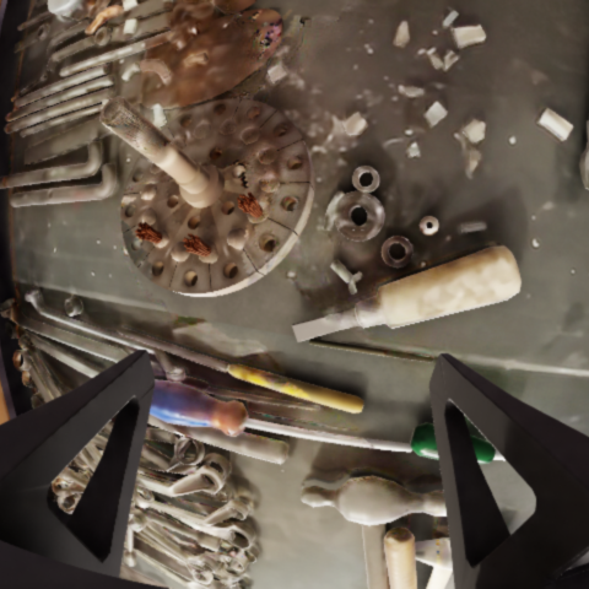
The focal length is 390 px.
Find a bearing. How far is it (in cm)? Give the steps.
Pixel: (361, 231)
Edges: (358, 191), (358, 241)
Size in pixels = 241 - 191 = 50 px
Physical size ≈ 3.0 cm
Depth = focal length × physical size / size in pixels = 390 × 3.0 / 50 = 23.4 cm
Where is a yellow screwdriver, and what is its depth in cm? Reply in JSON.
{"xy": [331, 395], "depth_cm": 26.1}
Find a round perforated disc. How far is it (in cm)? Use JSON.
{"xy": [176, 158], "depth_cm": 18.7}
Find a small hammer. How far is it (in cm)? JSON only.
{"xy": [399, 578], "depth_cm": 24.7}
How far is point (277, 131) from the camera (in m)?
0.232
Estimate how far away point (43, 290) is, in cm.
35.5
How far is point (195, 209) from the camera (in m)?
0.230
